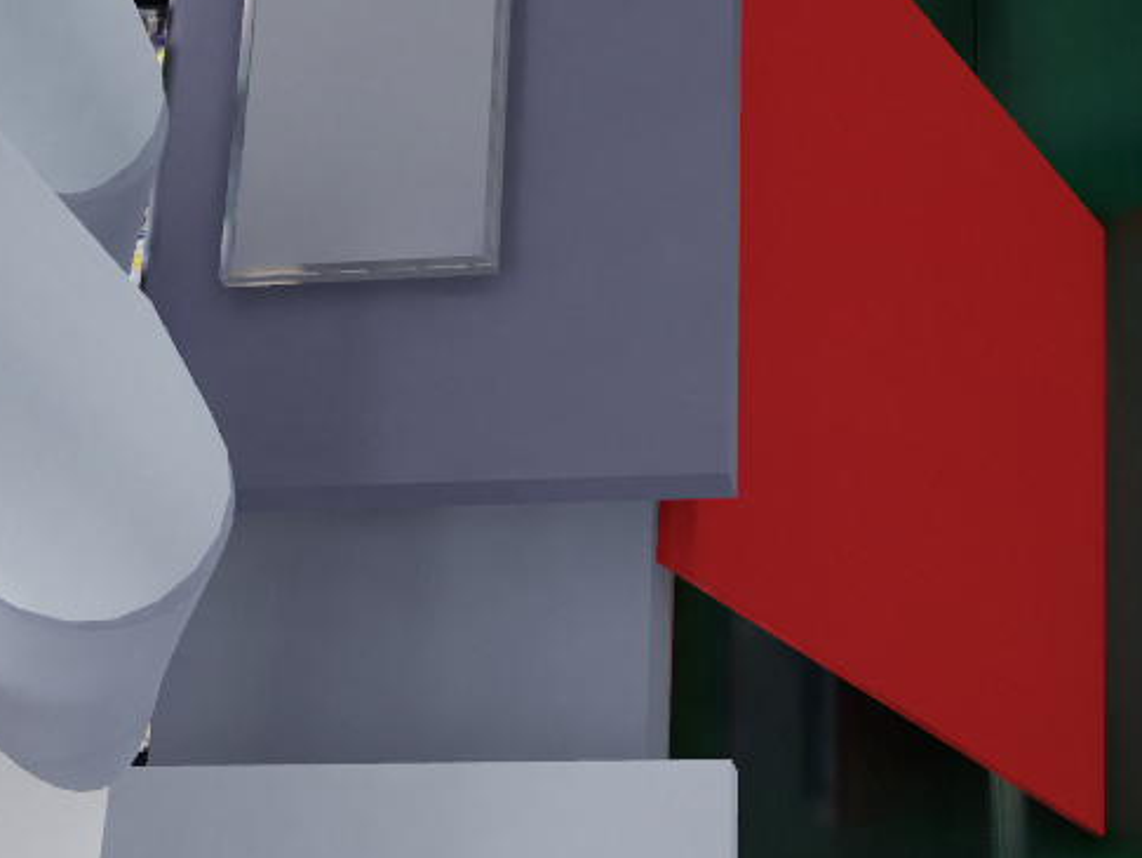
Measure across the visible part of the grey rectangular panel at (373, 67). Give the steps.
True size ≈ 9.9 cm
Edges: (239, 61), (507, 74)
Apparent size = √((507 - 239)² + (74 - 61)²) = 268 px
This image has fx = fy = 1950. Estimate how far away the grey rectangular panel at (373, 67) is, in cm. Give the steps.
Distance from the camera = focal length × true size / apparent size = 1950 × 9.9 / 268 = 72.0 cm
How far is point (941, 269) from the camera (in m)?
0.94
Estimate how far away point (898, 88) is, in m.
0.91
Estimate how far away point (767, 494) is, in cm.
74.0
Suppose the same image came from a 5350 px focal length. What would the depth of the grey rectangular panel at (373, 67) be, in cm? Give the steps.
Distance from the camera = focal length × true size / apparent size = 5350 × 9.9 / 268 = 197.6 cm
